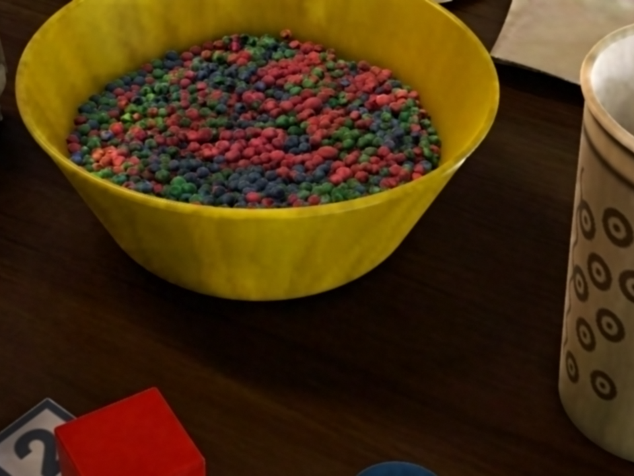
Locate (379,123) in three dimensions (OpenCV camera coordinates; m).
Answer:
(0.025, -0.045, 0.454)

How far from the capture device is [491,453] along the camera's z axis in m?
0.373

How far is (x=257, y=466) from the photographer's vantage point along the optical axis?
36.5 cm

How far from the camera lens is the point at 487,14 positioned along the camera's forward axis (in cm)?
59.6

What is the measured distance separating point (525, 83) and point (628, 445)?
227mm

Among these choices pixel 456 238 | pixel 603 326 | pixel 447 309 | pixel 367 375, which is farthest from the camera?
pixel 456 238

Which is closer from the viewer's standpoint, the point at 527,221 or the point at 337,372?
the point at 337,372

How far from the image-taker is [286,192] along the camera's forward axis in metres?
0.428

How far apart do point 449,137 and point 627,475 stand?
5.73 inches

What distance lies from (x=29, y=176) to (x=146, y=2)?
3.41 inches

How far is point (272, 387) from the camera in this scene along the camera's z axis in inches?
15.40

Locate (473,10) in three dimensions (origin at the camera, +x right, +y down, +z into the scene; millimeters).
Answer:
(81, -118, 598)

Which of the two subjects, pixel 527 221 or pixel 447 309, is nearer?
pixel 447 309

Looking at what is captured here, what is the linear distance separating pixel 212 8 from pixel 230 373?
17.4 cm

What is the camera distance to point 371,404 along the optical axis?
387 mm

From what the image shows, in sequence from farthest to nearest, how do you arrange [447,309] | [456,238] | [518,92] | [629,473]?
[518,92] > [456,238] > [447,309] > [629,473]

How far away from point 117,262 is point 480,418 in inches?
5.88

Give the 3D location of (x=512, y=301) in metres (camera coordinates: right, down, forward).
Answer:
(0.073, 0.024, 0.429)

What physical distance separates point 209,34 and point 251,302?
13.3cm

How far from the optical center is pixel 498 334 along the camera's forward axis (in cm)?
41.6

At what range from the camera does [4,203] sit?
1.511 ft

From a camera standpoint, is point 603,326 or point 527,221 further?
point 527,221

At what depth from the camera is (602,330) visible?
345 mm
